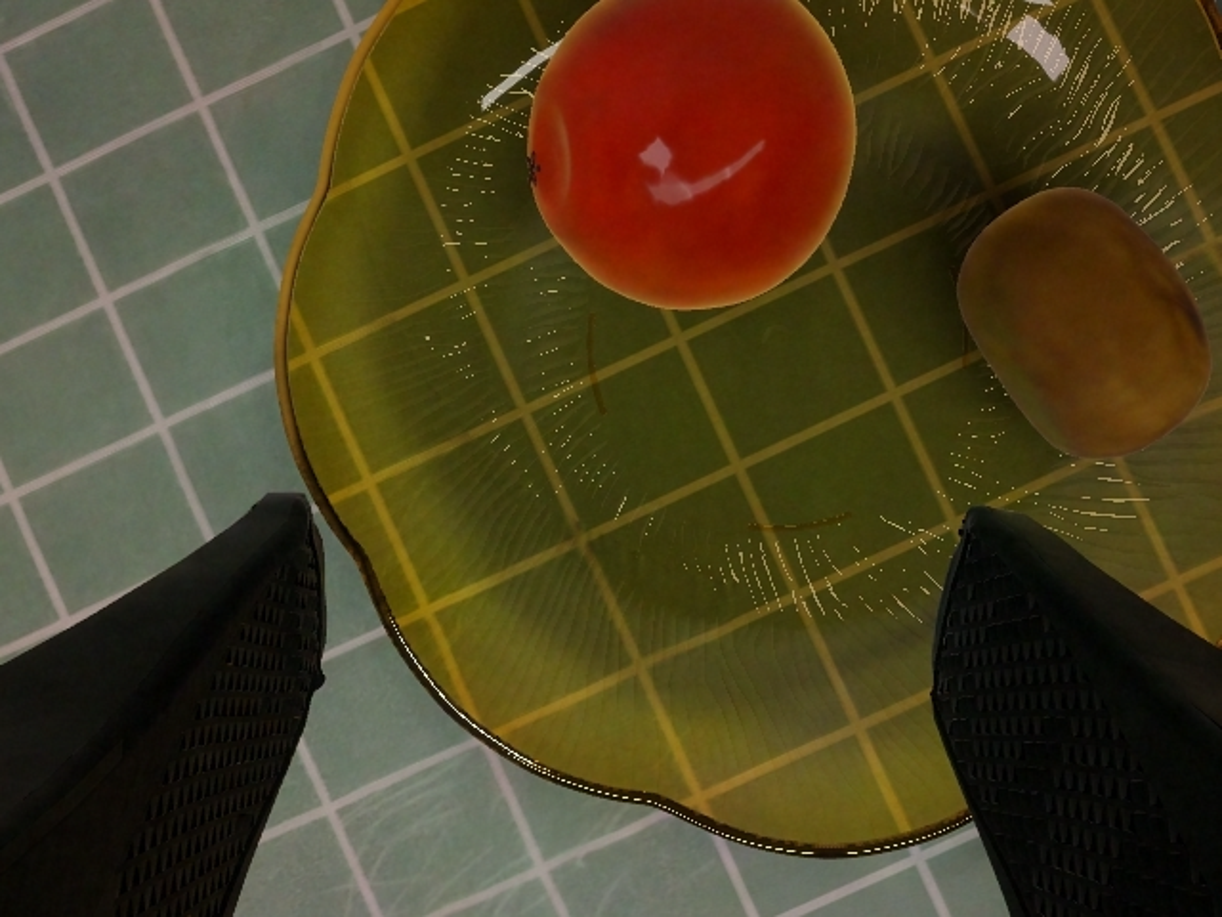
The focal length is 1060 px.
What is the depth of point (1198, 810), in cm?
7.0
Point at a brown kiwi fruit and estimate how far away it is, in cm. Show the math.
Location: (1114, 304)
Opposite edges: (1010, 208), (1163, 437)
Size in the image = sqrt((1163 - 1010)**2 + (437 - 208)**2) = 275 px
True size ~ 6.4 cm
Distance = focal length * true size / size in the image = 1060 * 6.4 / 275 = 24.7 cm
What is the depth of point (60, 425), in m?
0.30
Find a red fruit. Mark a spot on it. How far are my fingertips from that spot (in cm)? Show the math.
Where the fingertips would meet: pixel (642, 567), depth ~ 12.1 cm
Red fruit: pixel (743, 182), depth ~ 21.5 cm
Ahead = object depth - fingertip depth = 21.5 - 12.1 = 9.4 cm
Right of the fingertips ~ 2.3 cm
Down from the fingertips ~ -6.9 cm
Total distance = sqrt(ahead**2 + right**2 + down**2) = sqrt(9.4**2 + 2.3**2 + (-6.9)**2) = 11.9 cm
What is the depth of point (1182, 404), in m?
0.24
